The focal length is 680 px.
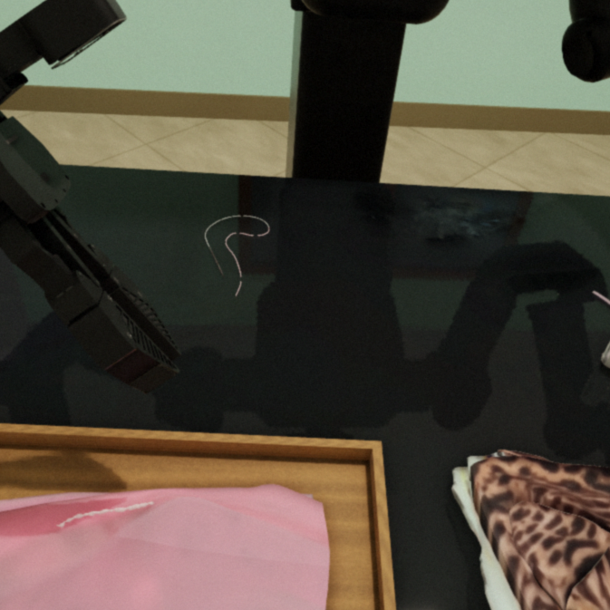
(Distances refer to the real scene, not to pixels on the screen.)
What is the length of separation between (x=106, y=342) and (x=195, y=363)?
0.233 meters

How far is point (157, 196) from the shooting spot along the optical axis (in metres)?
0.833

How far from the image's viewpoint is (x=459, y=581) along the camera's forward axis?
0.504 metres

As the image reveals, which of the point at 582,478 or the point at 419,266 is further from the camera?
the point at 419,266

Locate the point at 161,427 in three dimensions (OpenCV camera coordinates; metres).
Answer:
(-0.124, 0.106, 0.586)

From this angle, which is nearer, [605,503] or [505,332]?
[605,503]

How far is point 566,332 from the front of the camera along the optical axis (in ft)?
2.320

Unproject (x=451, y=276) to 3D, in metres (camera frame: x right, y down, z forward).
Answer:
(0.165, -0.031, 0.760)

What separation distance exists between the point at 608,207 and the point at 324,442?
1.829 feet

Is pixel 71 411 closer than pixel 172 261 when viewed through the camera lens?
Yes

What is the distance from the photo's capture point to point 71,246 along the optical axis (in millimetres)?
435

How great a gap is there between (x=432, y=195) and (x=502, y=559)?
505 millimetres

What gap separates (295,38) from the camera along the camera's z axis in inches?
42.86

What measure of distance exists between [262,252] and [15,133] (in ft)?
1.261

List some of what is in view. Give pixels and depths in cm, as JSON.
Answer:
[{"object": "pink fabric", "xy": [49, 570], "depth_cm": 45.1}, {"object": "wooden tray wall", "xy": [167, 439], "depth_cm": 54.8}]

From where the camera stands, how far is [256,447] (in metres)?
0.555

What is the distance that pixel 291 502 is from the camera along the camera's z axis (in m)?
0.519

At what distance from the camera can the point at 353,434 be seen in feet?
1.950
